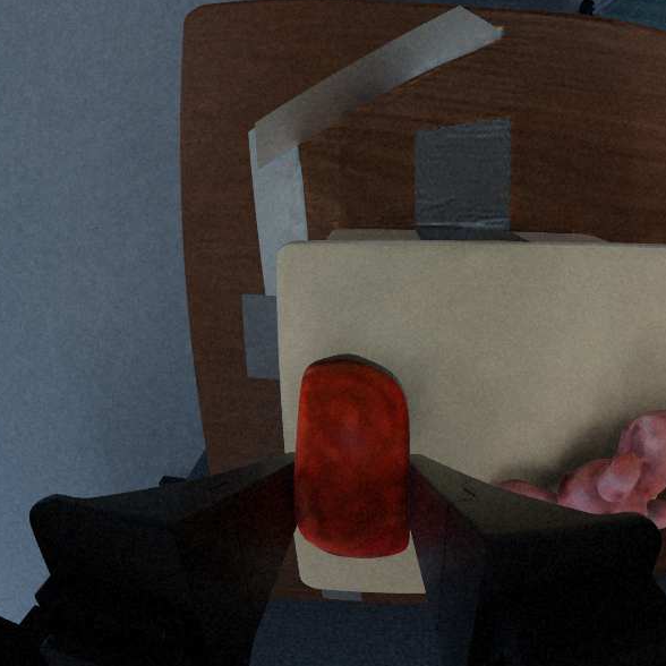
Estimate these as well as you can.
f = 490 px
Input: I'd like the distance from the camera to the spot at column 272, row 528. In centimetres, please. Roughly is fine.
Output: About 11 cm.
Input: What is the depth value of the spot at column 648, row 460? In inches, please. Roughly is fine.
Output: About 5 in.
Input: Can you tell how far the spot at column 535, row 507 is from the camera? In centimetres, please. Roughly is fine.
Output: About 7 cm.
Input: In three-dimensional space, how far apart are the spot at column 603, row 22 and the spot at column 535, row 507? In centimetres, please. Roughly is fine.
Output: About 25 cm.
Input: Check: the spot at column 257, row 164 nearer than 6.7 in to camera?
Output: No.
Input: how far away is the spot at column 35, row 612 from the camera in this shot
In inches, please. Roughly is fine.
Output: About 3 in.
